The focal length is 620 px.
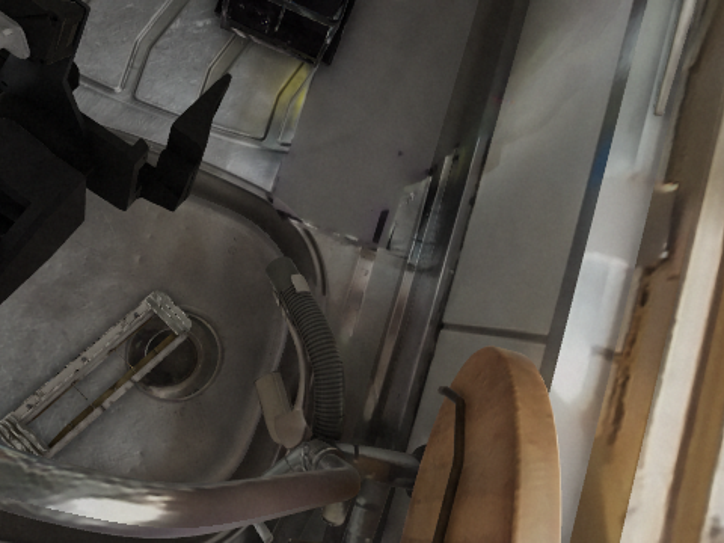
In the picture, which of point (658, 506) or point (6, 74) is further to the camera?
point (658, 506)

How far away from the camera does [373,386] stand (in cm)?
57.2

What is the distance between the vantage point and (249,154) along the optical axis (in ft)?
1.81

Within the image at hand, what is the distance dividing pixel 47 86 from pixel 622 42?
1.127ft

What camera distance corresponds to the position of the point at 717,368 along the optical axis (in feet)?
1.14

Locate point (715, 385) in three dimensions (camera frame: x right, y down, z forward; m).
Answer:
(0.201, 0.065, 0.348)

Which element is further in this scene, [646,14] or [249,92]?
[249,92]

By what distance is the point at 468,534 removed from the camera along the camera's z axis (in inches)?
10.72

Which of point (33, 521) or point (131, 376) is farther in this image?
point (131, 376)

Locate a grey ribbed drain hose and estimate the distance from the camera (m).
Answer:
(326, 394), 0.462 m

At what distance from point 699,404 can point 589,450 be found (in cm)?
6.7

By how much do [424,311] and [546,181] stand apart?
0.16 meters

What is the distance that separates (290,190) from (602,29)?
0.28 meters

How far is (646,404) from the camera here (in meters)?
0.34

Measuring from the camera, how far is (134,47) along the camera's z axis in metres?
0.53

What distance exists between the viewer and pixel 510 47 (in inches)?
22.49

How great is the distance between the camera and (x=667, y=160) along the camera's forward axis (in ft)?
1.26

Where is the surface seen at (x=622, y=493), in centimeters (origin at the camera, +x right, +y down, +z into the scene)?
(14.1, 12.1, 33.4)
